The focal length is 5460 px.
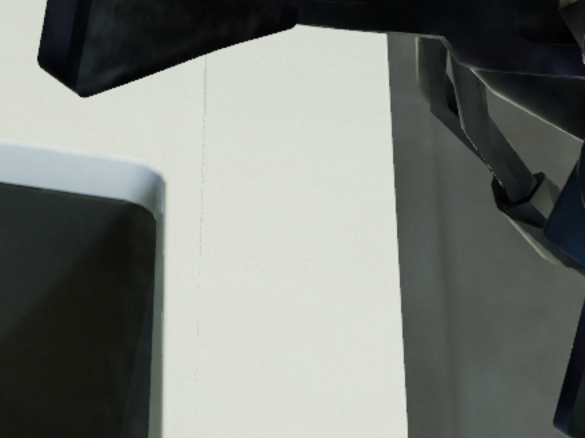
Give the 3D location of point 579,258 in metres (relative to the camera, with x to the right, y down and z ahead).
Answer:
(0.041, 0.006, 0.785)

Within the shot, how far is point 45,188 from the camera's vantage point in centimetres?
201.0

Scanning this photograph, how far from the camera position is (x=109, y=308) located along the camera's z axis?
80.25 inches

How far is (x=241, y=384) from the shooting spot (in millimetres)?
1895

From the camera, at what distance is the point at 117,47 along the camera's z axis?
63.5 cm

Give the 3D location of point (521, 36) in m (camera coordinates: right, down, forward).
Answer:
(0.028, -0.022, 0.669)

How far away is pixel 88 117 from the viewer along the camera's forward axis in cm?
202.1

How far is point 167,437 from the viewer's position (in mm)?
1860

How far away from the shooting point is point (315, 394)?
6.225 feet

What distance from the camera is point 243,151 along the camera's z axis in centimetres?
202.1

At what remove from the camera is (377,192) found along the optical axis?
201.4 cm

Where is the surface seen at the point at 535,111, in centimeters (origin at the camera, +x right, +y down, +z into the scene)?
(3.5, -1.6, 79.4)
